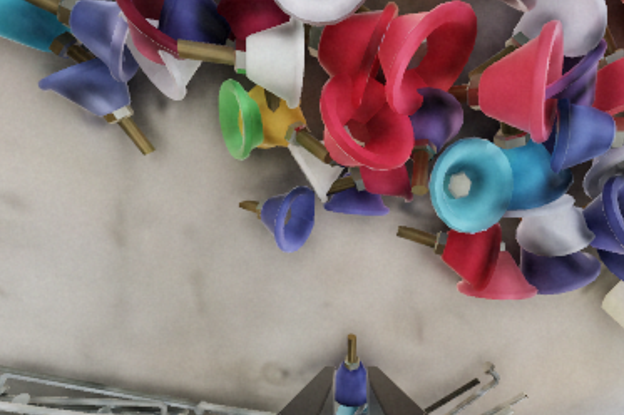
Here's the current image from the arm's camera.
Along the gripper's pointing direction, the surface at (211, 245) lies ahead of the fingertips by 1 centimeter.
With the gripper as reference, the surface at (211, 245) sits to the left.
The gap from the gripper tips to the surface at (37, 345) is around 15 centimeters.
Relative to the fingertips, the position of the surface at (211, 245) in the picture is higher.
